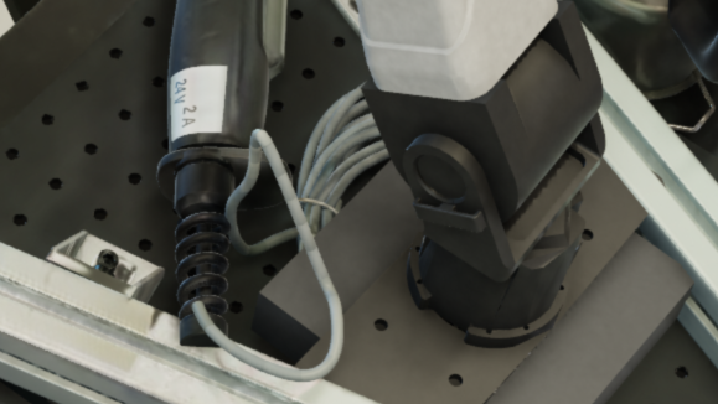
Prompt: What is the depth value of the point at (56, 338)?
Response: 998 mm

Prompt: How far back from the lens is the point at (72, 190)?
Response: 1088 mm

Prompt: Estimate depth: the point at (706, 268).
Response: 1069 mm

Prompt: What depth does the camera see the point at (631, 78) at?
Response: 1173 mm

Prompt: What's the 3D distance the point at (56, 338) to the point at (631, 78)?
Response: 332 mm

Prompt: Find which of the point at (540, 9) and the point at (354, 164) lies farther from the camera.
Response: the point at (354, 164)

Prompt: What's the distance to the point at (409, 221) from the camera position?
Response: 1068 mm

